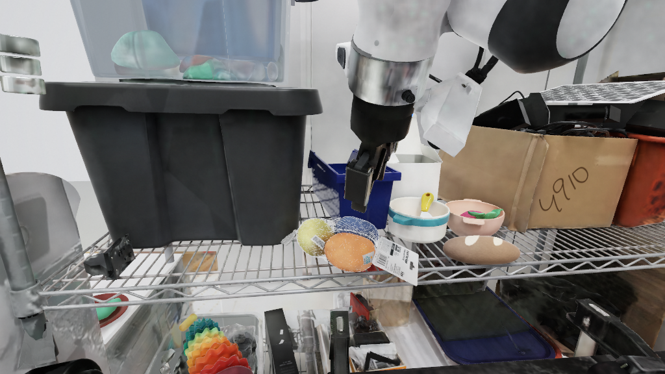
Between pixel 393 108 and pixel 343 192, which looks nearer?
pixel 393 108

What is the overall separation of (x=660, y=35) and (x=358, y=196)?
1073 mm

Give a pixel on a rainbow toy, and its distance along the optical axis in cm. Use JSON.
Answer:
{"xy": [225, 355], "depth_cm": 79.3}

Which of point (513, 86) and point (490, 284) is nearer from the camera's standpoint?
point (513, 86)

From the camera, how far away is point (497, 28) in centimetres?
25.2

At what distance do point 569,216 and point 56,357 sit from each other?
100.4 cm

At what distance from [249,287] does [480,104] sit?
1.575 meters

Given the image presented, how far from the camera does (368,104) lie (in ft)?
1.099

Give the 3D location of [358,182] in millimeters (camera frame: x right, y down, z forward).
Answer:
(32, -6, 367)

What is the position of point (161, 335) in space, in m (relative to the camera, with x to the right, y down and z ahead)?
(-0.508, 0.441, 0.910)

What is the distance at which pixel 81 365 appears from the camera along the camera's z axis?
0.192 metres

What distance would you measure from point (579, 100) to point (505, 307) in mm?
660

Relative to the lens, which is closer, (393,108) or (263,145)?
(393,108)

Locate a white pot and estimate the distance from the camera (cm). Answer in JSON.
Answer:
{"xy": [403, 217], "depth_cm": 59.9}

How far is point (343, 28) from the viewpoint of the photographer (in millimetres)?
1411

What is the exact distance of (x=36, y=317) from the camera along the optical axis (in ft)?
1.473

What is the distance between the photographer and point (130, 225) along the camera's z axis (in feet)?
1.781

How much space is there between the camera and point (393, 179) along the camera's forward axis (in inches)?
23.95

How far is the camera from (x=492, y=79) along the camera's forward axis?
150.0cm

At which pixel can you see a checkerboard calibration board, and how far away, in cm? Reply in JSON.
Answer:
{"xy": [559, 95], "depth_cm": 80.0}
